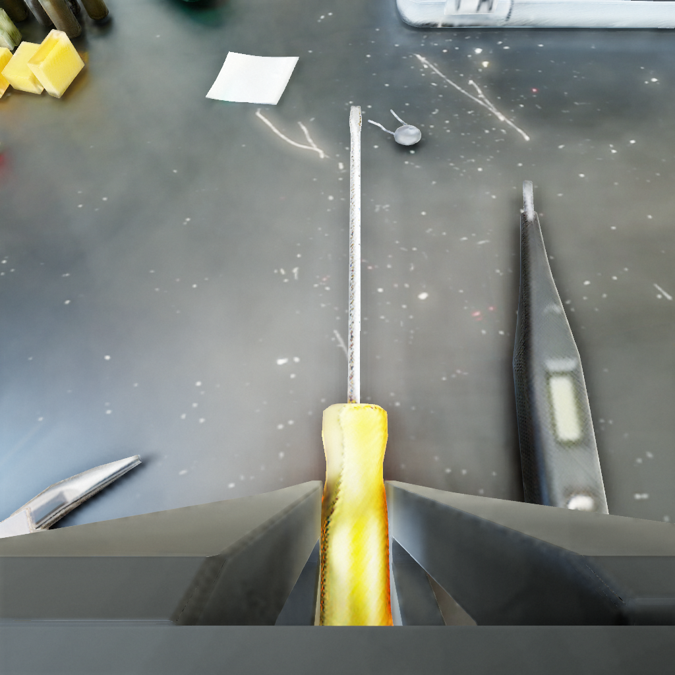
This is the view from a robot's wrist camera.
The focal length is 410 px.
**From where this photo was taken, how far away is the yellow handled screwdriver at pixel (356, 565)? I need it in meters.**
0.082

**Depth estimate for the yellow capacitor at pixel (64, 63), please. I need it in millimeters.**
158

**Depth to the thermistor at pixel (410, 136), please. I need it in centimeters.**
14.7

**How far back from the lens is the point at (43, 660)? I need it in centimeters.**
1.7

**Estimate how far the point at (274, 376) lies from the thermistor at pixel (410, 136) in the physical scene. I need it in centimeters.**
9.7

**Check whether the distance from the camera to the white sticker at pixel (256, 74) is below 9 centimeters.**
No.

